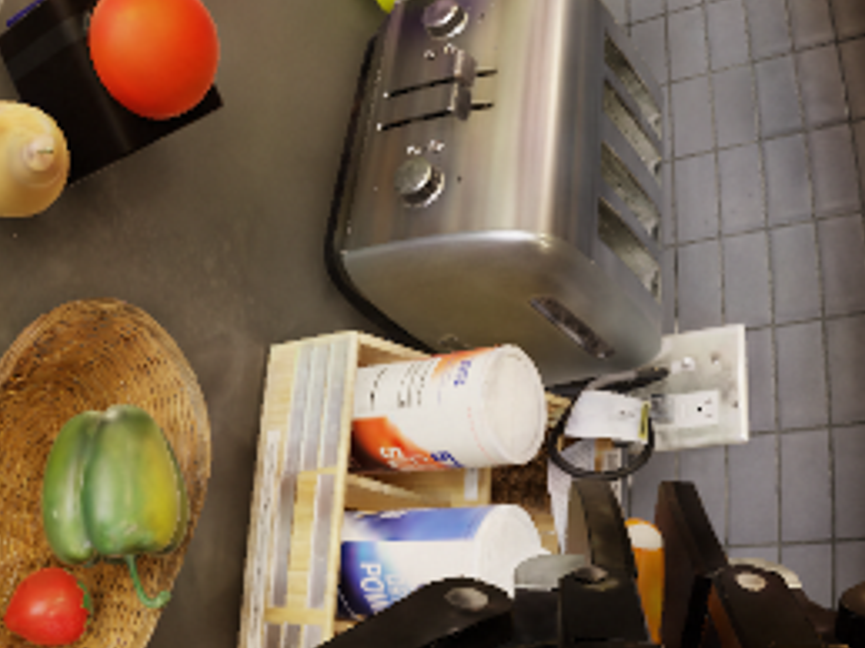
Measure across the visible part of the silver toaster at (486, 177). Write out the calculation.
Actual size ≈ 29.0 cm
Endpoints: (337, 177), (663, 177)
Size in the image = 663 − 337 = 326 px
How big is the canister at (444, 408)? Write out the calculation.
Actual size ≈ 12.7 cm
Endpoints: (354, 415), (544, 402)
Size in the image = √((544 − 354)² + (415 − 402)²) = 190 px
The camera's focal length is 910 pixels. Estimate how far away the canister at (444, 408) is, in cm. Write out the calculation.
Distance from the camera = focal length × actual size ÷ size in the image = 910 × 12.7 ÷ 190 = 60.8 cm
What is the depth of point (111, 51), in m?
0.452
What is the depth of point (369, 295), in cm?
70.0
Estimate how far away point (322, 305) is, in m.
0.718
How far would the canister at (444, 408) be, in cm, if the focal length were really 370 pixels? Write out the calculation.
Distance from the camera = focal length × actual size ÷ size in the image = 370 × 12.7 ÷ 190 = 24.7 cm
